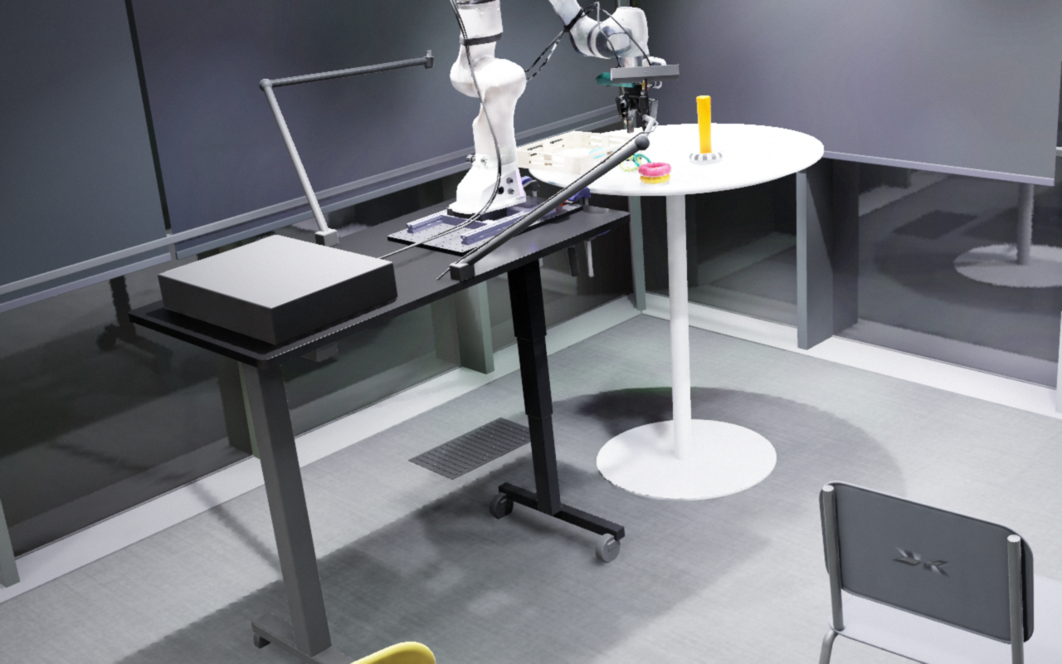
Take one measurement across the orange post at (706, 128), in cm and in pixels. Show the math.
True size ≈ 19.6 cm
Edge pixels: (706, 95), (706, 161)
Size in pixels = 161 − 95 = 66 px
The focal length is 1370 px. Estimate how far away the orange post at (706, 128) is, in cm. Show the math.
Depth = focal length × true size / size in pixels = 1370 × 19.6 / 66 = 406.8 cm
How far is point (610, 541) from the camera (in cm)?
402.9
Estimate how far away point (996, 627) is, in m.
2.60
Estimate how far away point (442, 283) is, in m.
3.33
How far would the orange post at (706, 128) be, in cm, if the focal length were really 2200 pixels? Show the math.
Depth = focal length × true size / size in pixels = 2200 × 19.6 / 66 = 653.3 cm
